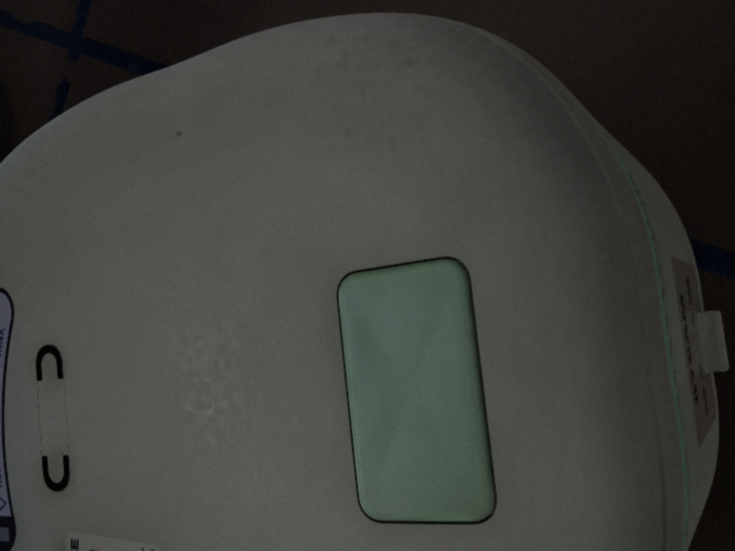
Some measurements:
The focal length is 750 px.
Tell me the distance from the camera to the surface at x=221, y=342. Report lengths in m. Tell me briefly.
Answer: Depth: 0.151 meters.
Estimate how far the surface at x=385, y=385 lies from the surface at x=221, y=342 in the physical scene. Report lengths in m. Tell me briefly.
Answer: Straight line: 0.038 meters.
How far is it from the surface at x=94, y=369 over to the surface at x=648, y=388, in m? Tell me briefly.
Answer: About 0.117 meters, straight-line.
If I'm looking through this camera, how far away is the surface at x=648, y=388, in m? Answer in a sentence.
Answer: That's 0.129 meters.
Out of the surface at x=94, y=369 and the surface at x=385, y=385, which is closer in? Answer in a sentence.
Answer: The surface at x=385, y=385 is nearer.
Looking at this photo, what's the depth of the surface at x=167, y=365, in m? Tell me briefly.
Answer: Approximately 0.158 meters.
